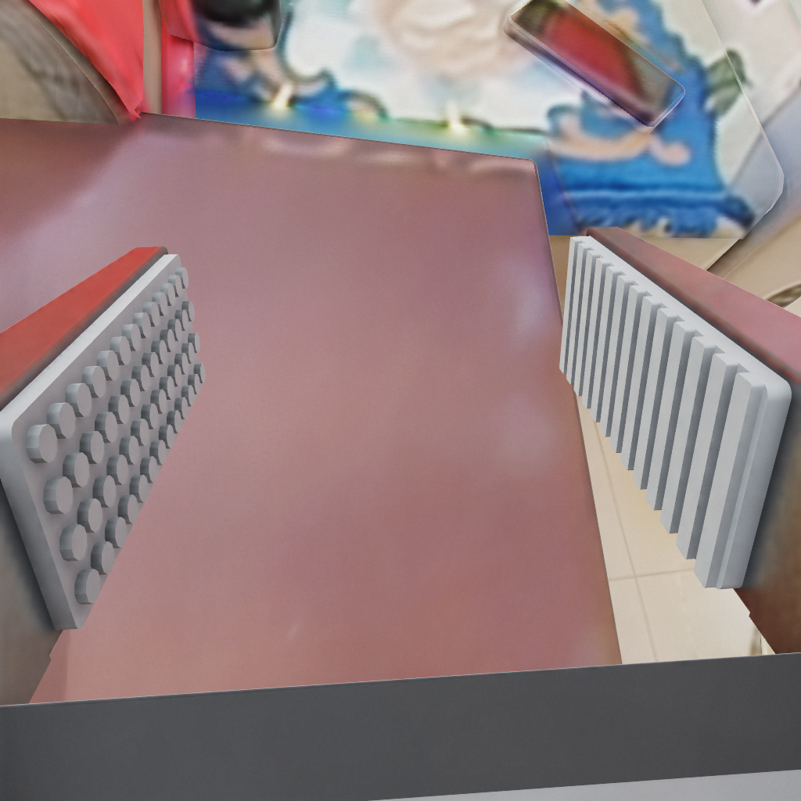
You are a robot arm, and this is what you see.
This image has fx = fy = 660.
Is the surface at (574, 485) found on the right side of the jaws from the camera's view? Answer yes or no. Yes
Next target the surface at (557, 483): what gripper-frame move gets the fingertips there, in cm? Head 11 centimetres right, 19 centimetres down and 22 centimetres forward.
In order to align with the surface at (466, 316), should the arm translate left or right? Hmm, right.
Point the gripper at the surface at (466, 316): going by the camera picture, up or down? Direction: down.
